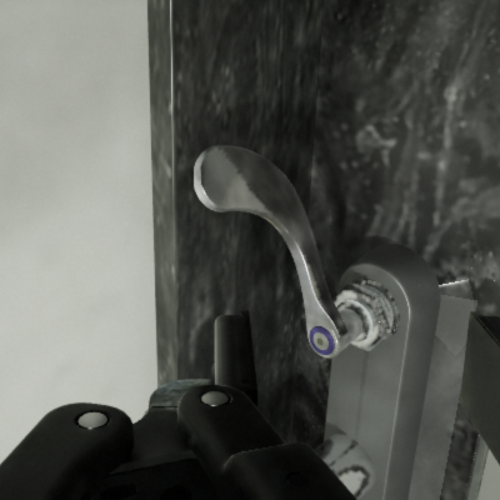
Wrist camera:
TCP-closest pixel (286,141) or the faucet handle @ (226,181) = The faucet handle @ (226,181).
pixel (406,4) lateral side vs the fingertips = Right.
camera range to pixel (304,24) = 36.9 centimeters.
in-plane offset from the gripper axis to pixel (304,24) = 1.2 centimeters to the right and 6.8 centimeters up.
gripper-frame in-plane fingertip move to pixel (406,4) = 5.5 centimeters to the right and 7.7 centimeters up.
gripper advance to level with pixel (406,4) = 20.4 centimeters.
